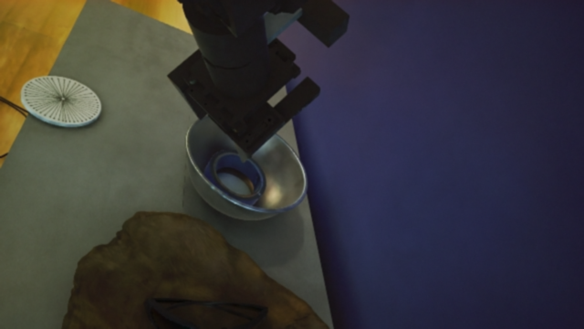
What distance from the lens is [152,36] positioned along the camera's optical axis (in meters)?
0.872

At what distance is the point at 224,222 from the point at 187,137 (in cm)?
13.4

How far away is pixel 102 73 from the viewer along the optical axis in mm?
714

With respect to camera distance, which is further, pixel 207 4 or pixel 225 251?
pixel 225 251

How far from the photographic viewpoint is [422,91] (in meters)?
0.596

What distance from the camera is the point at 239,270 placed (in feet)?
1.765

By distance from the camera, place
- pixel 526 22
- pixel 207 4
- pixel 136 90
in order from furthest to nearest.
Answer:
pixel 136 90 → pixel 526 22 → pixel 207 4

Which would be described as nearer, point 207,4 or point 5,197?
point 207,4

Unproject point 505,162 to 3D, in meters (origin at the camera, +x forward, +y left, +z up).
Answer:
(0.452, -0.227, 0.002)

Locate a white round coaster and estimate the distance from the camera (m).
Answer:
(66, 95), 0.628 m

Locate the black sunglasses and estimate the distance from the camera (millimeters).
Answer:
(162, 313), 436 millimeters

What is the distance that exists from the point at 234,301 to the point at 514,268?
31.2 centimetres

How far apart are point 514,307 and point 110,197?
47.9cm

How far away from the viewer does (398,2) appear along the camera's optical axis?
0.703 metres

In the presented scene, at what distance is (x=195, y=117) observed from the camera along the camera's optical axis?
2.487ft

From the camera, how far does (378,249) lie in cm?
59.3

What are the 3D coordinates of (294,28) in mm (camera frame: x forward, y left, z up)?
(1076, -6, 342)

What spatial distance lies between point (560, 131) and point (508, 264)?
0.138 m

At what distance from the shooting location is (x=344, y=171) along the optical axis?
2.346ft
